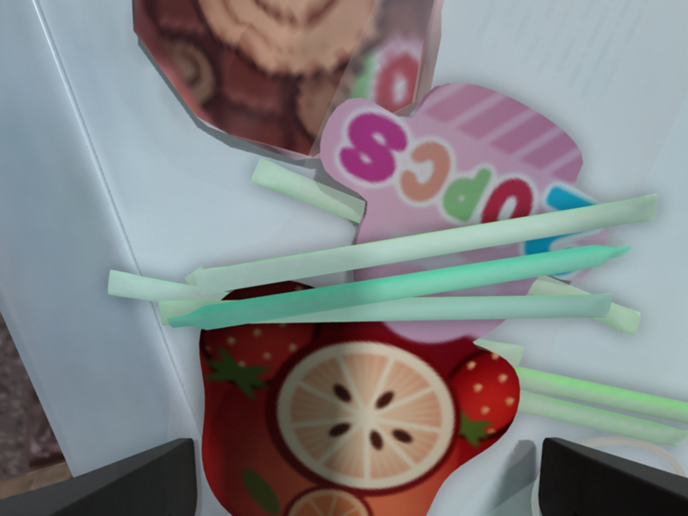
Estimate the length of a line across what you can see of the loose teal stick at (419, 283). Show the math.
Real span ≈ 7.8 cm
Edges: (169, 323), (629, 250)
Span in the image = √((629 - 169)² + (323 - 250)²) = 466 px
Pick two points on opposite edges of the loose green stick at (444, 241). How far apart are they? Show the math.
Real span ≈ 7.8 cm
Edges: (196, 283), (657, 206)
Span in the image = √((657 - 196)² + (283 - 206)²) = 467 px
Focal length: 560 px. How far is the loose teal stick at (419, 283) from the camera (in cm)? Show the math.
Distance from the camera = focal length × real span / span in the image = 560 × 7.8 / 466 = 9.4 cm
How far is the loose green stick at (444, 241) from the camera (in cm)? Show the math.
Distance from the camera = focal length × real span / span in the image = 560 × 7.8 / 467 = 9.4 cm
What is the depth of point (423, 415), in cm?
10.5
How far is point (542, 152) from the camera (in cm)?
9.4
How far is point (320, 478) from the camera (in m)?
0.108
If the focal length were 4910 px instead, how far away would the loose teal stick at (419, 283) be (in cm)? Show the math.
Distance from the camera = focal length × real span / span in the image = 4910 × 7.8 / 466 = 82.2 cm
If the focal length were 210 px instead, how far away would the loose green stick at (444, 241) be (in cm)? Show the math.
Distance from the camera = focal length × real span / span in the image = 210 × 7.8 / 467 = 3.5 cm
